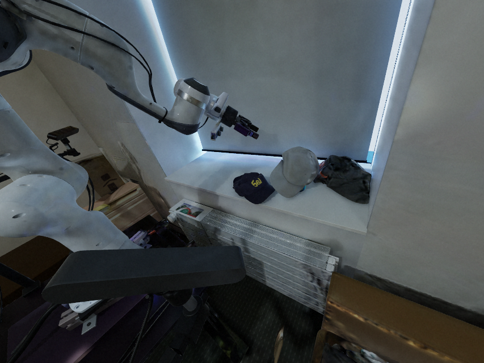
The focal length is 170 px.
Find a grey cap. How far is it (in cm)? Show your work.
Pixel: (290, 182)
Opposite edges: (275, 189), (312, 152)
Size in the image = √((312 - 275)² + (189 - 152)²) = 52 px
True size ≈ 23.9 cm
Distance from the camera = focal length · true size / size in the image = 170 · 23.9 / 52 = 78.1 cm
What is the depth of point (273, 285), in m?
1.024
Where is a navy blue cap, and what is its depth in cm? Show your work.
Pixel: (257, 183)
Opposite edges: (242, 196), (263, 175)
Size in the image = √((263 - 242)² + (196 - 175)²) = 30 px
True size ≈ 15.5 cm
Distance from the camera = focal length · true size / size in the image = 170 · 15.5 / 30 = 87.8 cm
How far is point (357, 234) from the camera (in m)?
0.662
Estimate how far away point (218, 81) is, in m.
1.004
